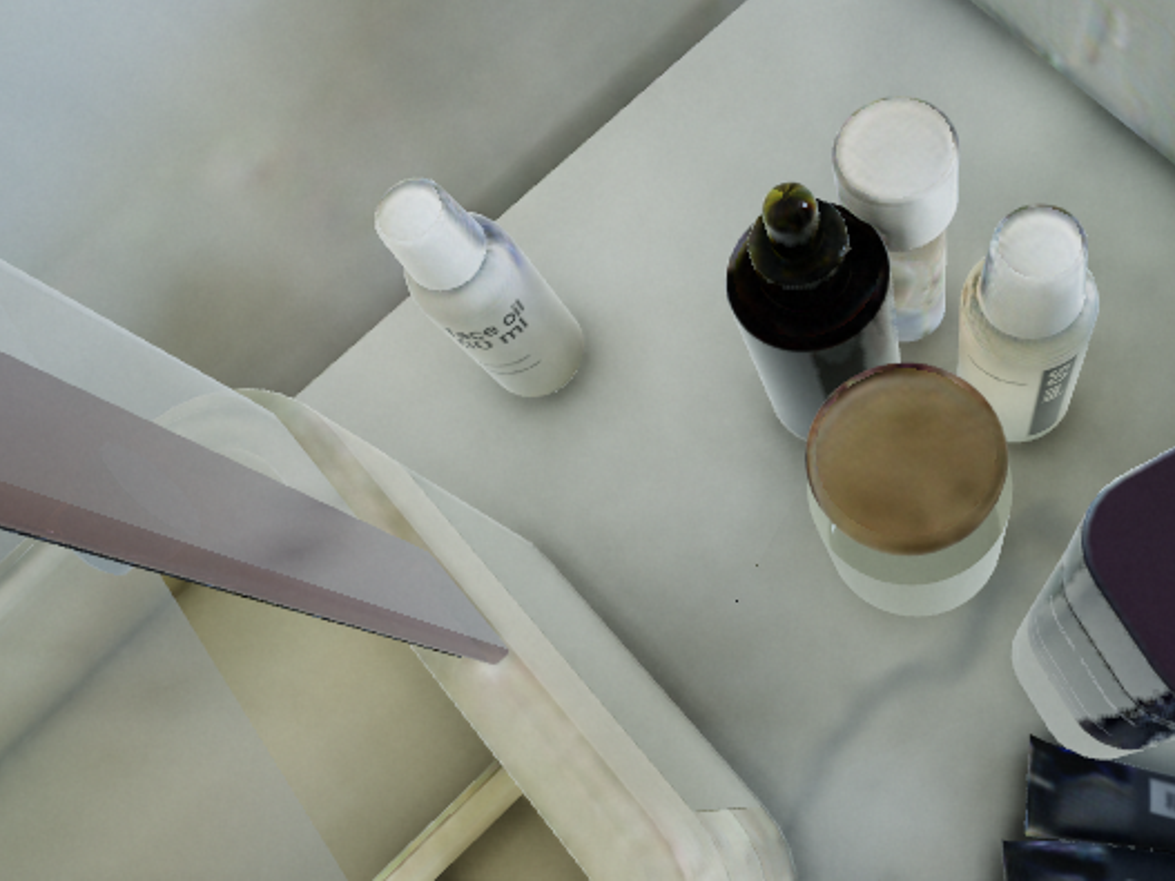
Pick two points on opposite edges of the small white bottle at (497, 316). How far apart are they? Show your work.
Real size: about 3.4 cm
Edge pixels: (462, 349), (541, 276)
Size in pixels = sqrt((541 - 462)^2 + (349 - 276)^2) = 108 px
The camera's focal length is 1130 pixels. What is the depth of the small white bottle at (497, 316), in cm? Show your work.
Depth = focal length * real size / size in pixels = 1130 * 3.4 / 108 = 35.6 cm
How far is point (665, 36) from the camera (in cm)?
43.6
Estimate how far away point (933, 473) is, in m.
0.262
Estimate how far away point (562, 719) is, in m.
0.211
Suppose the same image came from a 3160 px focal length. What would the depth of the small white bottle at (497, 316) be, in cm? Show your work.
Depth = focal length * real size / size in pixels = 3160 * 3.4 / 108 = 99.5 cm
